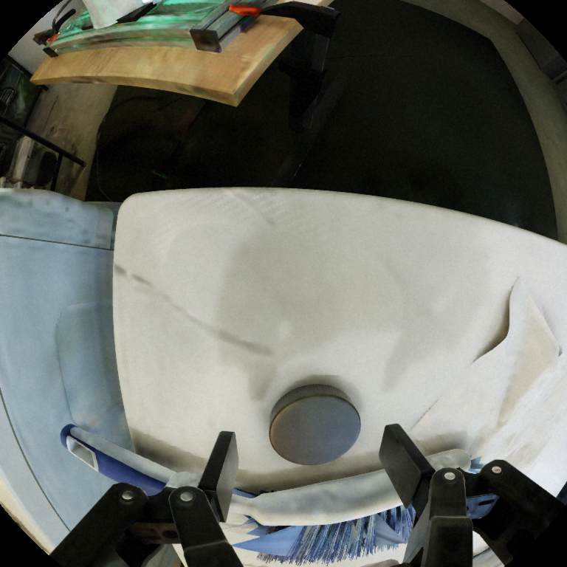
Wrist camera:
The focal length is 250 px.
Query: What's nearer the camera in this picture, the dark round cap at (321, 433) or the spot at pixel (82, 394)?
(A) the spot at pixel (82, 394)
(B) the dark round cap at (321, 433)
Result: B
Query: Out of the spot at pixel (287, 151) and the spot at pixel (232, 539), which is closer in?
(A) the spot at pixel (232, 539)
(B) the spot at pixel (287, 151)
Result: A
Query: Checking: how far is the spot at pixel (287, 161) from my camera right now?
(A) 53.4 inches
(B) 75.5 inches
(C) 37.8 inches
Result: C
